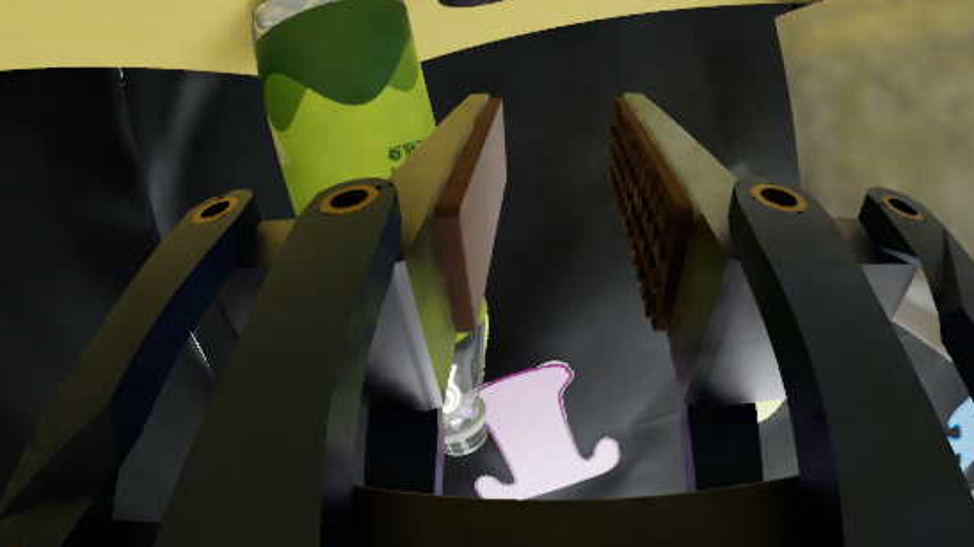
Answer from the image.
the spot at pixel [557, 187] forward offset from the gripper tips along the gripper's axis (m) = 0.37
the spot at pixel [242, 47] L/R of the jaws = left
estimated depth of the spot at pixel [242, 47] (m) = 0.15
